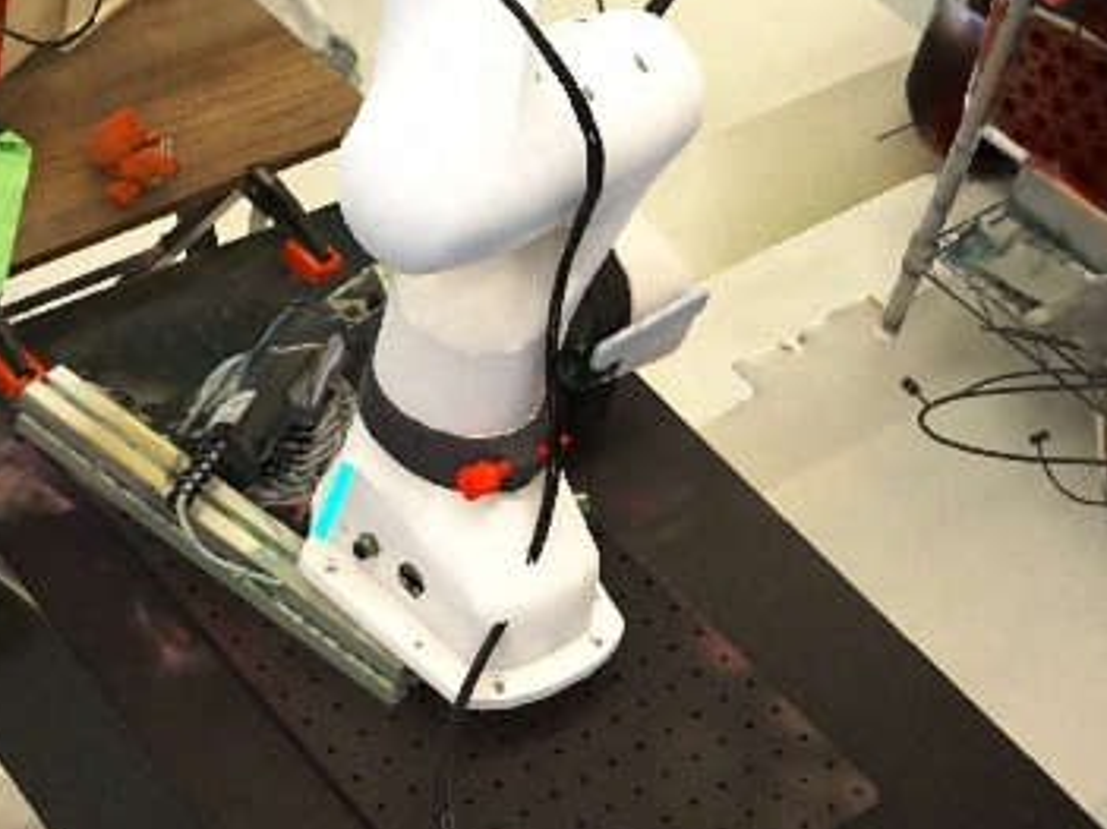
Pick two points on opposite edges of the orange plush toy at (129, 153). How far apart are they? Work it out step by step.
Real size: about 6.3 cm
Endpoints: (107, 117), (148, 185)
Size in the image = sqrt((148 - 107)^2 + (185 - 117)^2) = 79 px
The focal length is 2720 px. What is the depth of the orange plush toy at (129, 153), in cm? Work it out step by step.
Distance = focal length * real size / size in the image = 2720 * 6.3 / 79 = 216.9 cm
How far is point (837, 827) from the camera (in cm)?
171.8
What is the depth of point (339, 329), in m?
1.945
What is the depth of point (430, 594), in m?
1.701
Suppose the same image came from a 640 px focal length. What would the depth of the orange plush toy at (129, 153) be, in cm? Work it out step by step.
Distance = focal length * real size / size in the image = 640 * 6.3 / 79 = 51.0 cm
